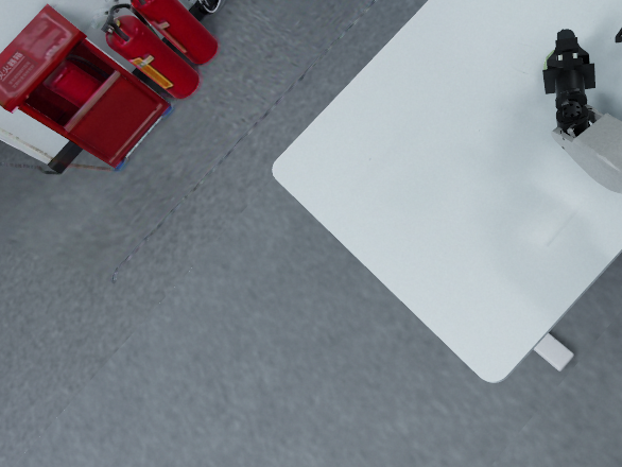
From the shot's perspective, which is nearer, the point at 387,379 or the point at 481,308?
the point at 481,308

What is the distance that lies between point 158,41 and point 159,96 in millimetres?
241

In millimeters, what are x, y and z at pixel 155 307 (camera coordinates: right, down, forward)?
(-583, 281, 2646)

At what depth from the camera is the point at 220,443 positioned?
2369 mm

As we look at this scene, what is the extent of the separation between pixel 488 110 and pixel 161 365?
163.4 cm

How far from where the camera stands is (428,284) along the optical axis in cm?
140.3

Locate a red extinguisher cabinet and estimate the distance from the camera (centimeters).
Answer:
[28,72], 242.5 centimeters

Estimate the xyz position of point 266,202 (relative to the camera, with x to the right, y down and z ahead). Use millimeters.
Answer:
(-161, -121, 2591)

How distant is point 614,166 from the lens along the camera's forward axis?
111.9cm

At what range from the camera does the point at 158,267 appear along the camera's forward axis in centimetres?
269.7

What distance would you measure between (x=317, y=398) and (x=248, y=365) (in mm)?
294

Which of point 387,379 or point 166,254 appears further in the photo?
point 166,254

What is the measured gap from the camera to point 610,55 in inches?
54.63

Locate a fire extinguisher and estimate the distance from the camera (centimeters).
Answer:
(178, 28), 272.9 centimeters

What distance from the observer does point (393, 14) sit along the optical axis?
262.4cm

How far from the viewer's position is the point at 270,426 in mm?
2313

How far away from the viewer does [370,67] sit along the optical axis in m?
1.63

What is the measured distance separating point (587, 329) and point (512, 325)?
0.82 metres
